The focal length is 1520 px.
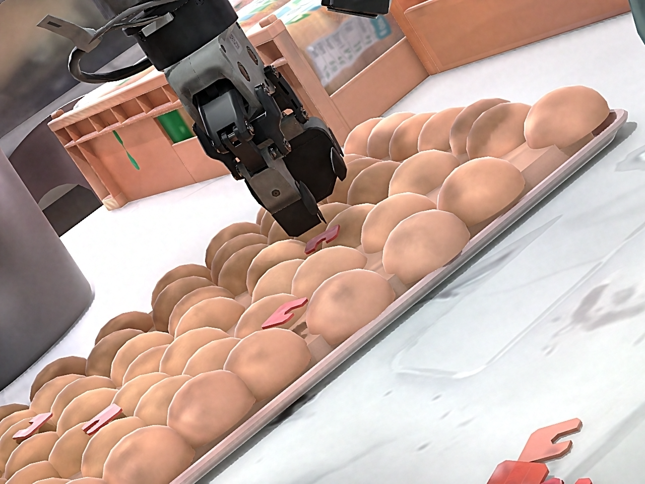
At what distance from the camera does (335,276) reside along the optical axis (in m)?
0.82

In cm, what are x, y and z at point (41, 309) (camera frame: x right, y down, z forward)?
(-23.0, 5.5, 124.5)

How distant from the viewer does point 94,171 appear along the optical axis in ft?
5.46

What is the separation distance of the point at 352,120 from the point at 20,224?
0.953 ft

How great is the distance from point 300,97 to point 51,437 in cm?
48.7

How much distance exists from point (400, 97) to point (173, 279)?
347 millimetres

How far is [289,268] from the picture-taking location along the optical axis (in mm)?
905

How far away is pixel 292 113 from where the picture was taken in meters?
0.92

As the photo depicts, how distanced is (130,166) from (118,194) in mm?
64

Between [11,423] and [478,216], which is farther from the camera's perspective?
[11,423]

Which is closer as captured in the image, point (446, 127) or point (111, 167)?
point (446, 127)

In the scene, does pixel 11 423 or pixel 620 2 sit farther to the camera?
pixel 620 2

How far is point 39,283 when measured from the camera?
4.112ft

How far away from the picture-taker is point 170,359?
881 millimetres

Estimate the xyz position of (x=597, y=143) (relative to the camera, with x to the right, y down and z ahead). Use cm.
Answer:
(15.4, -5.5, 85.1)

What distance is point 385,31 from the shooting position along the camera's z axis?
4.371ft

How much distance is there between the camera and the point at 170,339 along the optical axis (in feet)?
3.14
